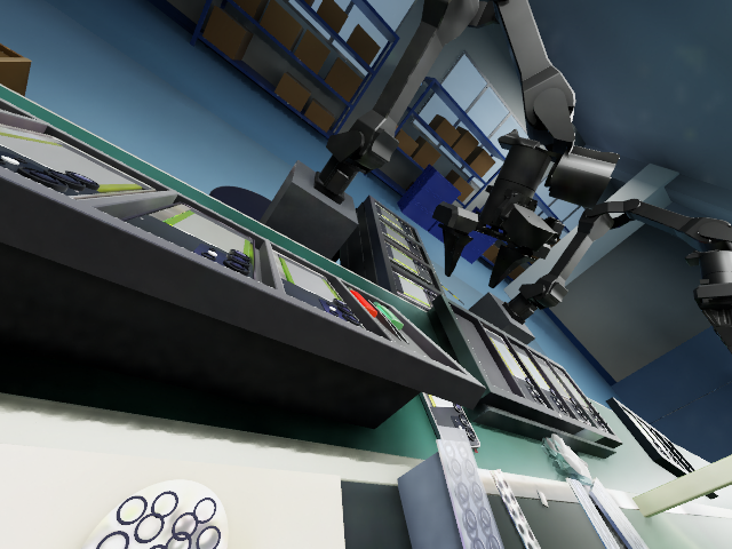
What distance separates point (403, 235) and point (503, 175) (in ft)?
1.747

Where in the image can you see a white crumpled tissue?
[571, 461]

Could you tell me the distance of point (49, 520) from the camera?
13.9 centimetres

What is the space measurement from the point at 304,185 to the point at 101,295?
401 mm

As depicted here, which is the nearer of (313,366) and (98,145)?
(313,366)

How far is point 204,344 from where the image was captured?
194 millimetres

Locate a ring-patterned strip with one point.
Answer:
(468,477)

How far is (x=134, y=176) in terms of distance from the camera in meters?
0.292

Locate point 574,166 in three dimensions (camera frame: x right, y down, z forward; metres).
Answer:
(0.260, -0.135, 0.335)

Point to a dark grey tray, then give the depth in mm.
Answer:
[254,305], 170 mm

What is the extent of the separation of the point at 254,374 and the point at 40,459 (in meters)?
0.100

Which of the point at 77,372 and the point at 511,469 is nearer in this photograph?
the point at 77,372

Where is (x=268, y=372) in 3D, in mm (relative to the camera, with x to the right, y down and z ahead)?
(-70, 71, 218)

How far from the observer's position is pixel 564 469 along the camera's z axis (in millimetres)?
444

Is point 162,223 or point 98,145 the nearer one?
point 162,223

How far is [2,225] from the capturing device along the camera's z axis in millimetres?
128

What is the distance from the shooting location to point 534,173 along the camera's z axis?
0.366 meters

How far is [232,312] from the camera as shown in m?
0.168

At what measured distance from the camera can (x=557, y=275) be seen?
2.585 ft

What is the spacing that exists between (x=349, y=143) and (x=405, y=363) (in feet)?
1.349
